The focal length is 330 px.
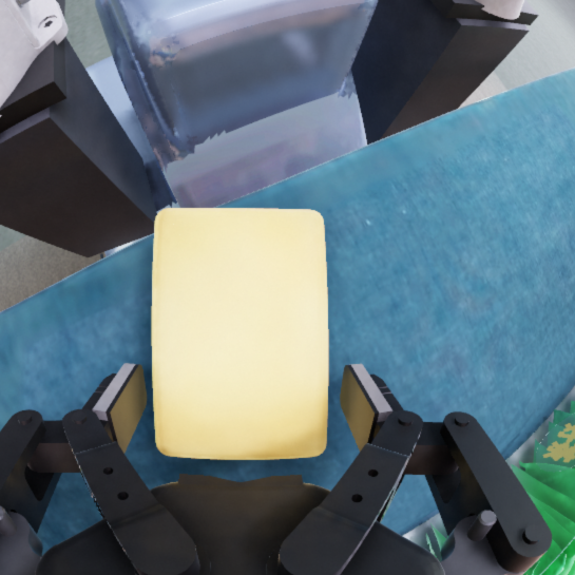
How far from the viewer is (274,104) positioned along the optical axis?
27.6 centimetres

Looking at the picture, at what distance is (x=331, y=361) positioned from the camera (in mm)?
166

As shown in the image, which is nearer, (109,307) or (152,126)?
(109,307)

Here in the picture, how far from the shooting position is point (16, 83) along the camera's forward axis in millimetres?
131

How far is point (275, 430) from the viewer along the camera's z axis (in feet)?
0.418

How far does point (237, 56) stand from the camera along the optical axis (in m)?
0.186

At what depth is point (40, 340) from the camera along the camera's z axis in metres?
0.146

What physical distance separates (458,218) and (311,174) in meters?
0.097

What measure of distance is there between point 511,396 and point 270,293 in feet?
0.603

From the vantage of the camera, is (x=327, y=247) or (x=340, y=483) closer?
(x=340, y=483)

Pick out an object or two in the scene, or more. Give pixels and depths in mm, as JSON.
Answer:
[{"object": "yellow sponge", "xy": [245, 312], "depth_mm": 129}]

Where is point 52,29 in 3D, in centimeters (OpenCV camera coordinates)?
(-16.5, -18.0, 13.3)

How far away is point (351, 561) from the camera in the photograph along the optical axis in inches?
1.96

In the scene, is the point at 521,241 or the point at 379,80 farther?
the point at 379,80

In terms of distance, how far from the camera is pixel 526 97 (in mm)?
205

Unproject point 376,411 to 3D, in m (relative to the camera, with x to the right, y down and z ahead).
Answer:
(0.030, 0.042, 0.101)

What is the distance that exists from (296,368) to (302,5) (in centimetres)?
22.6

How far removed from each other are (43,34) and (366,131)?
1.503ft
